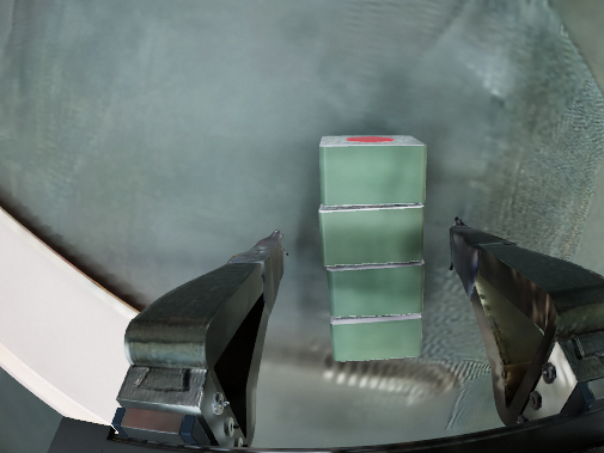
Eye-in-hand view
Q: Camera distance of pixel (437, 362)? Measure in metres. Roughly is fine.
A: 0.19 m
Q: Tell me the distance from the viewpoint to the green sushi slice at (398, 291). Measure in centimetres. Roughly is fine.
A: 14 cm
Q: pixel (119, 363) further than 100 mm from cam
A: yes
